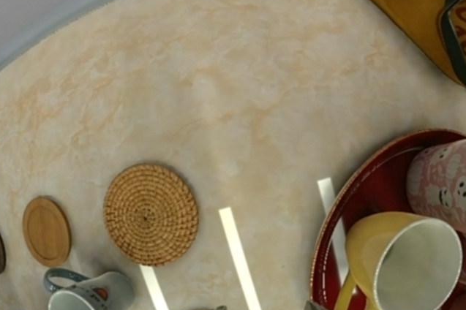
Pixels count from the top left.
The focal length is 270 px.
- the yellow cup seen at (405, 248) distance (gripper tips): 193 mm
- forward fingertip travel left to the light brown wooden coaster seen at (39, 217): 135 mm
- wrist-cam TCP alignment to the blue-grey cup seen at (96, 306): 137 mm left and 87 mm down
- the spot at (388, 32) vertical misalignment, end effector frame: 123 mm up
- wrist cam up-down from the gripper's centerline to the spot at (112, 25): 133 mm up
- the woven tan coaster seen at (134, 200) along-axis distance ahead of gripper: 145 mm
- TCP correction for the spot at (419, 289): 139 mm right and 77 mm down
- the woven tan coaster seen at (134, 200) horizontal offset from tool tip: 127 mm left
